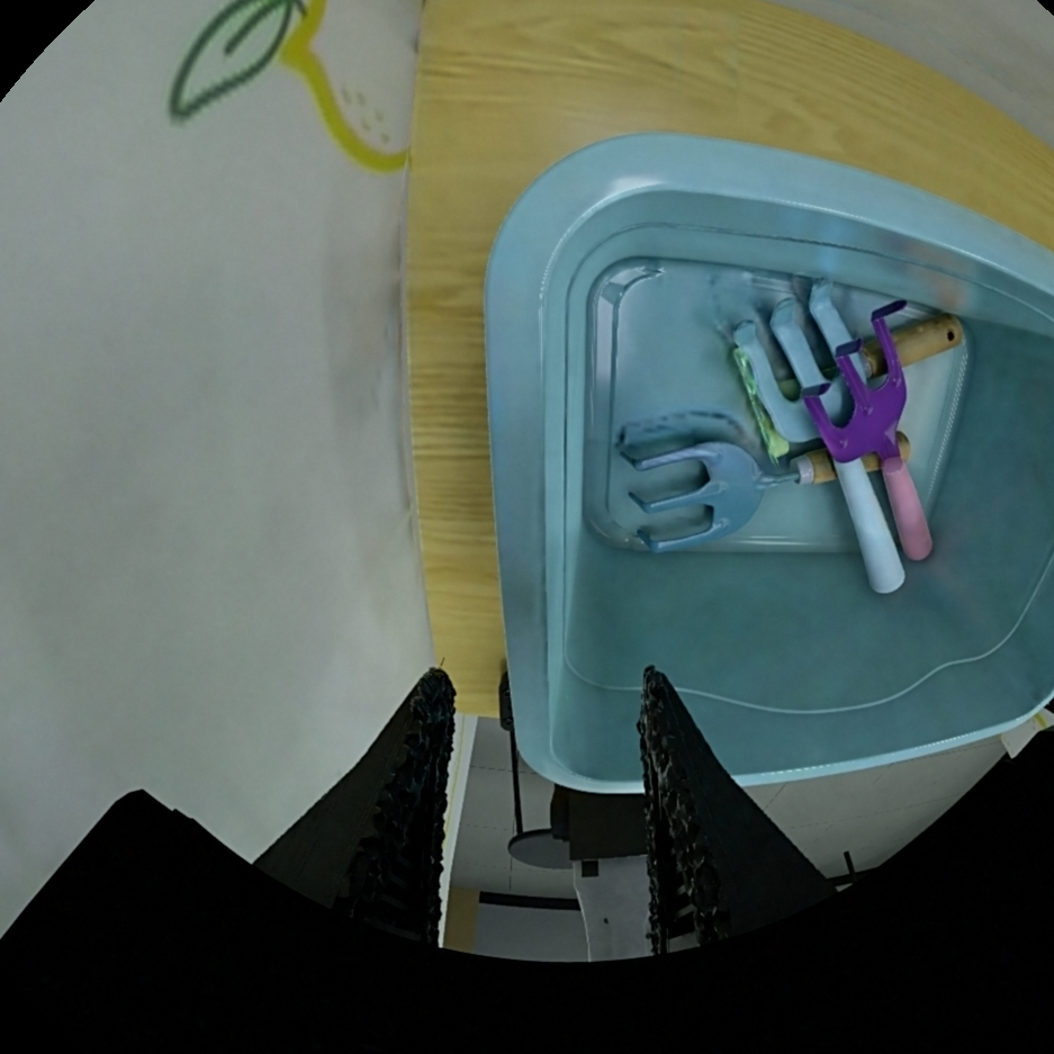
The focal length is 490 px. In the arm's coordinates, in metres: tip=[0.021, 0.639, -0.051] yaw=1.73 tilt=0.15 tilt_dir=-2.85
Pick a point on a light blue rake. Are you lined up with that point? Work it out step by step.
Light blue rake: at (873, 531)
Going straight down, the gripper lands at: (552, 572)
Offset right in the image ≈ 0.191 m
Offset up in the image ≈ -0.045 m (measured parallel to the ground, though from here the point appears above the landing spot)
Image right, in the arm's axes = (cos(yaw), sin(yaw)) = (cos(1.73), sin(1.73)) = (-0.159, 0.987)
Image up, in the arm's axes = (-sin(yaw), cos(yaw)) = (-0.987, -0.159)
Move = offset right · image right + offset up · image up = 0.191 · (-0.159, 0.987) + (-0.045) · (-0.987, -0.159) = (0.014, 0.196) m
Target = tip + move = (0.021, 0.639) + (0.014, 0.196) = (0.035, 0.835) m
Length of the move = √(0.014² + 0.196²) = 0.196 m
Lined up (within 0.02 m)? 0.196 ≥ 0.02, so no
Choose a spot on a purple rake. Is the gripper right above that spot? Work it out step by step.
Purple rake: at (880, 411)
Going straight down, the gripper lands at: (552, 572)
Offset right in the image ≈ 0.184 m
Offset up in the image ≈ 0.026 m
Image right, in the arm's axes = (cos(yaw), sin(yaw)) = (cos(1.73), sin(1.73)) = (-0.159, 0.987)
Image up, in the arm's axes = (-sin(yaw), cos(yaw)) = (-0.987, -0.159)
Move = offset right · image right + offset up · image up = 0.184 · (-0.159, 0.987) + 0.026 · (-0.987, -0.159) = (-0.055, 0.177) m
Target = tip + move = (0.021, 0.639) + (-0.055, 0.177) = (-0.034, 0.816) m
Length of the move = √((-0.055)² + 0.177²) = 0.185 m
Lined up (within 0.02 m)? 0.185 ≥ 0.02, so no
